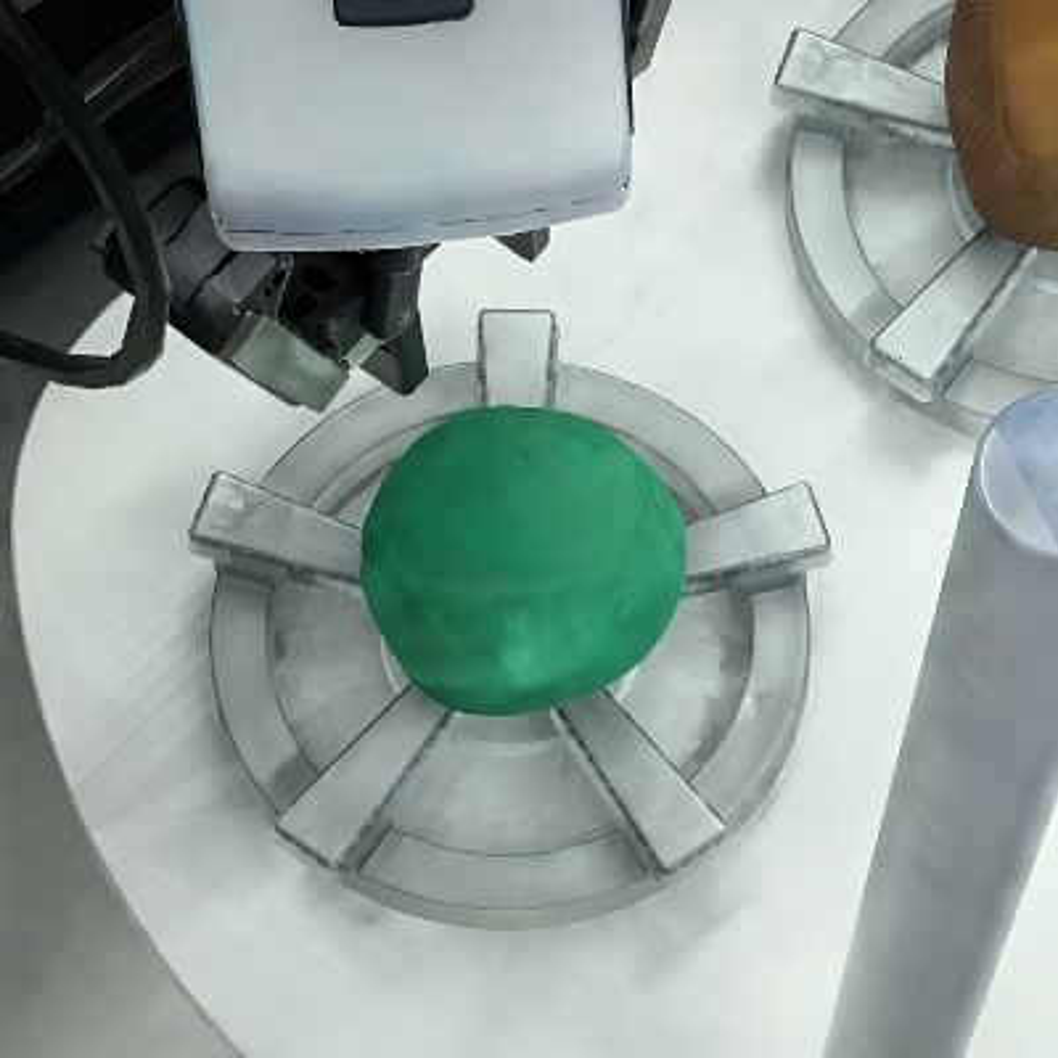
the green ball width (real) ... 6.8 cm.
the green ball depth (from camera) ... 82.0 cm.
